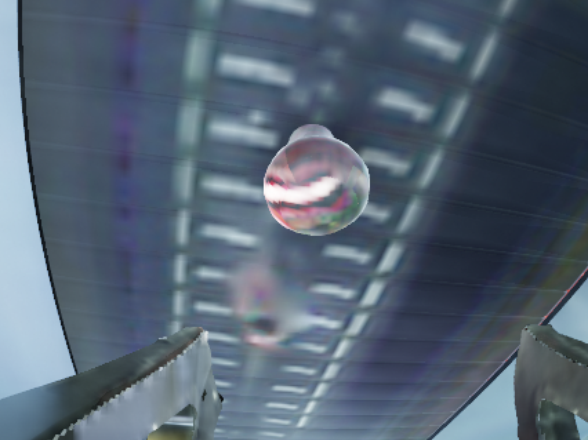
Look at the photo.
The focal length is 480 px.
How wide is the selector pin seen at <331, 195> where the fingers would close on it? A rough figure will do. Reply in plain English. I'd estimate 3 centimeters.
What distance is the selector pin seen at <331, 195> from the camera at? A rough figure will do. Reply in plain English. It's about 12 centimeters away.
